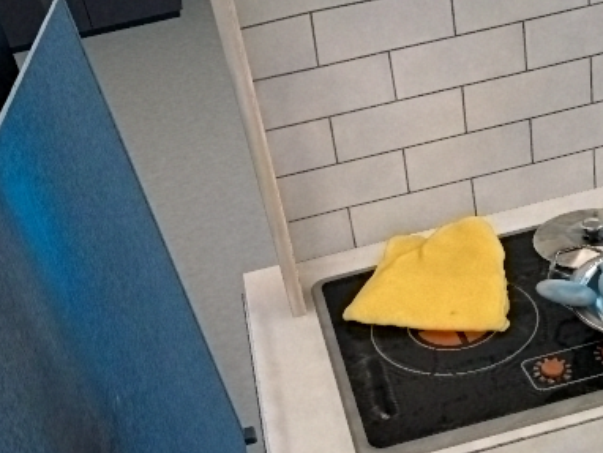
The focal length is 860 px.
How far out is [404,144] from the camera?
2.089ft

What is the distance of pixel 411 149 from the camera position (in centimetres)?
63.9

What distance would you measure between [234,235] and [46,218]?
1.43 metres

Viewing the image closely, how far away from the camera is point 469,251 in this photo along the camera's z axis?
589 millimetres

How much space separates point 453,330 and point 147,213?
31.07 inches

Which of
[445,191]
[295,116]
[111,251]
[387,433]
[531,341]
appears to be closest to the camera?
[387,433]

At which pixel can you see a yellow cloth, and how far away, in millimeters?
[414, 273], 581 millimeters

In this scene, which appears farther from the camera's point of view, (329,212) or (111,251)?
(111,251)

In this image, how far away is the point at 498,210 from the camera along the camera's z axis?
26.52 inches

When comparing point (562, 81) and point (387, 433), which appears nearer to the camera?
point (387, 433)

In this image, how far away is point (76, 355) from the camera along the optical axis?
0.71 metres

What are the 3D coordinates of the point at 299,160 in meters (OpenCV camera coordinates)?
(-0.002, -0.048, 0.631)

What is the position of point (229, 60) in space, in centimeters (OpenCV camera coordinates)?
(-4.2, -9.8, 51.6)

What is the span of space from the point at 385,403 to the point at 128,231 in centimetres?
65.0

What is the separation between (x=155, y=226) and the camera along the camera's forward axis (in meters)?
1.29

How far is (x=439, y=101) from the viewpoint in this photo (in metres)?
0.62

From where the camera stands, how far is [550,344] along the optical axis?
51.6 centimetres

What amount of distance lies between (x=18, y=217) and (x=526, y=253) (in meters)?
0.39
